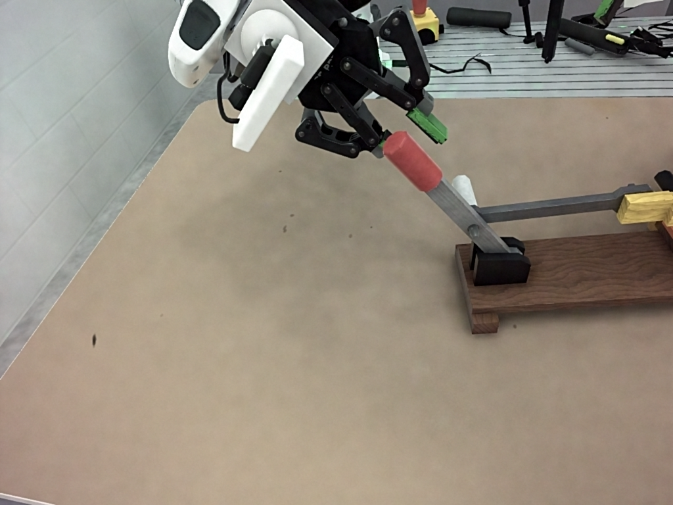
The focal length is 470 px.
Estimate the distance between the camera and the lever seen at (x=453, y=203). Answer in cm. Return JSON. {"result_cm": 36.8}
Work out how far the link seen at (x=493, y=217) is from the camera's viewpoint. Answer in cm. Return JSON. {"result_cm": 39.2}
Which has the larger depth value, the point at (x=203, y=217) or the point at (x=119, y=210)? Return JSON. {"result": "point at (x=119, y=210)"}
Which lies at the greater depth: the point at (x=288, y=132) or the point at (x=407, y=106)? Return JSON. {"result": "point at (x=288, y=132)"}
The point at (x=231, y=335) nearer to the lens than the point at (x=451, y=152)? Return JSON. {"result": true}
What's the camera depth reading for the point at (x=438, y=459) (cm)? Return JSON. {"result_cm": 35.7}
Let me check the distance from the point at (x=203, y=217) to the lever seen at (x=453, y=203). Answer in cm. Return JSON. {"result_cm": 33.2}
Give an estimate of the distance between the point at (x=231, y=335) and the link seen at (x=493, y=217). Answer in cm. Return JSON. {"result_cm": 26.3}
